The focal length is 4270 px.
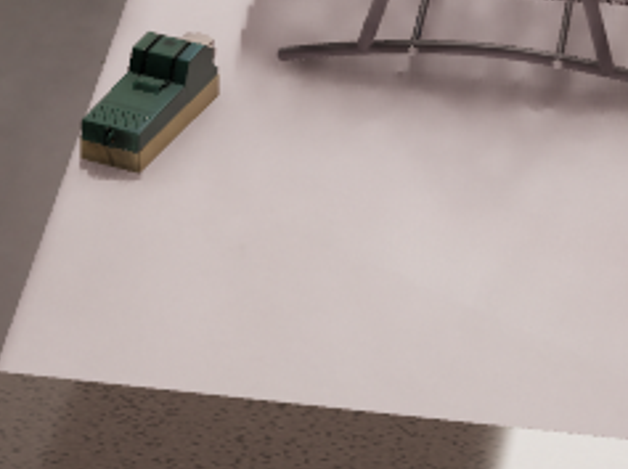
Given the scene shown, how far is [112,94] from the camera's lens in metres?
2.759

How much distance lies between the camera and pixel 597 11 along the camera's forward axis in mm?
2812

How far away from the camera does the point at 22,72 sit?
439.4 centimetres

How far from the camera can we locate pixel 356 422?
230.9cm

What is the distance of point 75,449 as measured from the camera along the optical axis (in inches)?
89.68

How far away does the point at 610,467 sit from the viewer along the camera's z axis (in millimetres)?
2281

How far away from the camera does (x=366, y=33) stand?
284.3 centimetres

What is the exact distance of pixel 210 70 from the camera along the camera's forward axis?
9.193 ft
